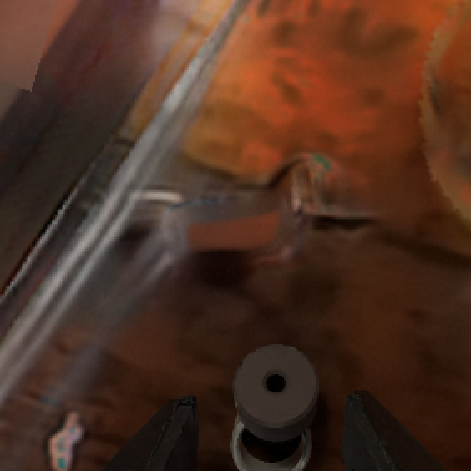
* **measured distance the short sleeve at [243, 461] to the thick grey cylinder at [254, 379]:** 21 millimetres
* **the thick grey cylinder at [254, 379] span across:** 17 millimetres
